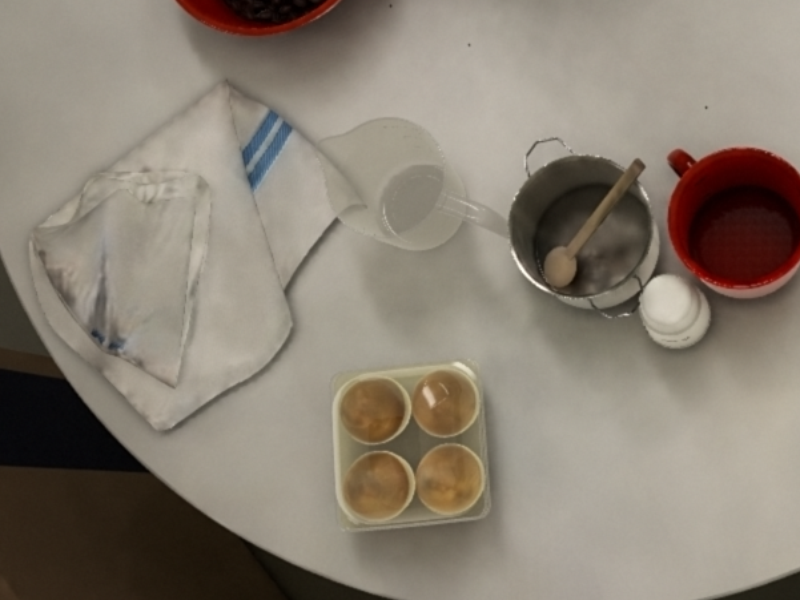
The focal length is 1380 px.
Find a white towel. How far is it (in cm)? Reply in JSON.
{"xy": [147, 290], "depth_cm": 98.9}
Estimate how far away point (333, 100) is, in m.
0.999
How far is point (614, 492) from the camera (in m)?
0.922
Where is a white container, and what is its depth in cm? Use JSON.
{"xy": [674, 310], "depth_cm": 86.5}
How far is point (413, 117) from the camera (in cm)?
98.8
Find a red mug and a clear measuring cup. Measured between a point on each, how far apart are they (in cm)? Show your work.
Red mug: at (712, 222), depth ≈ 94.1 cm
Clear measuring cup: at (418, 202), depth ≈ 97.5 cm
Offset in the image plane ≈ 20.5 cm
Depth offset = 97.5 - 94.1 = 3.4 cm
Total distance = √(offset in the image plane² + depth offset²) = √(20.5² + 3.4²) = 20.8 cm
